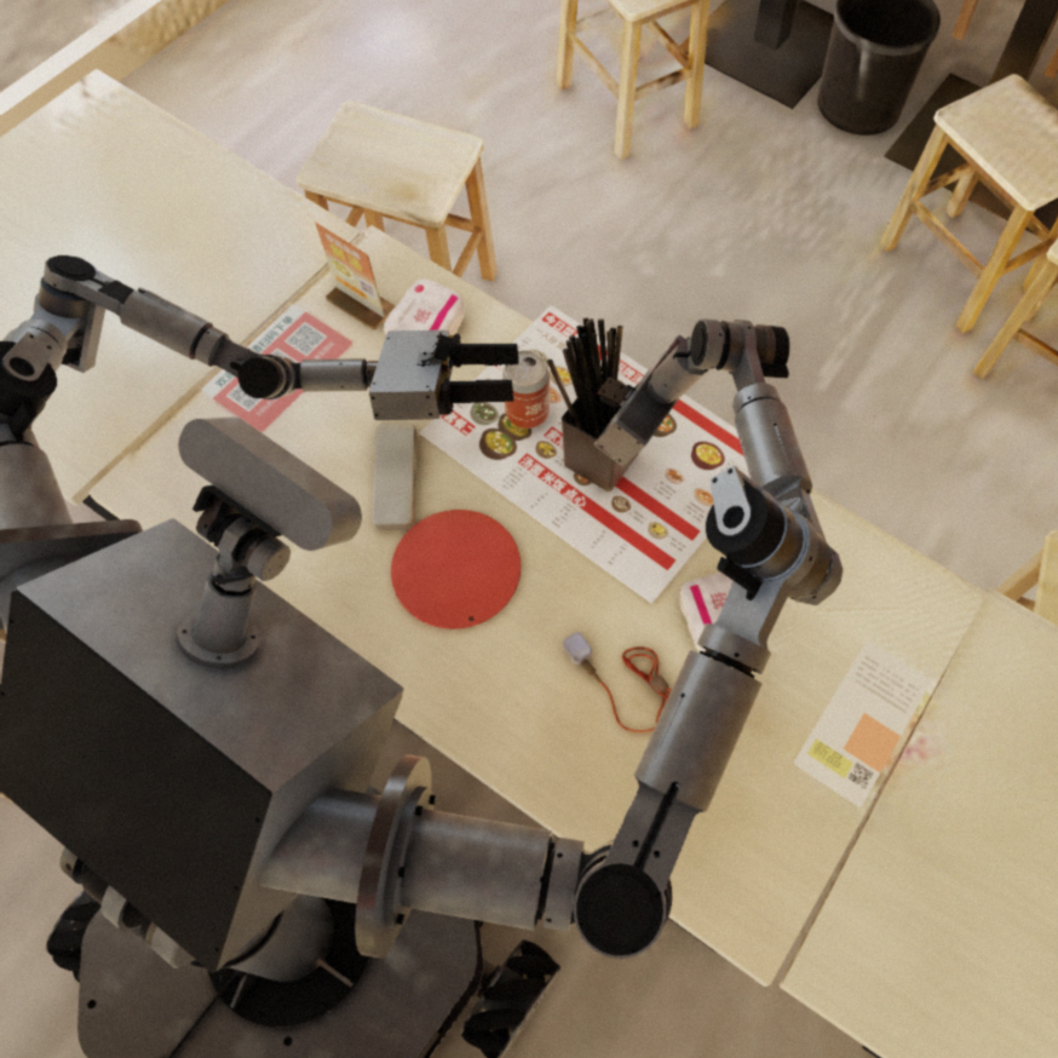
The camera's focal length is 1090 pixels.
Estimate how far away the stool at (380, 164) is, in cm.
231.0
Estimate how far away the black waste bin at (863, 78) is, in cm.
280.0
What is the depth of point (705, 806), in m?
0.872
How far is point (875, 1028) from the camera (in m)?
1.241
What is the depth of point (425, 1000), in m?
1.616
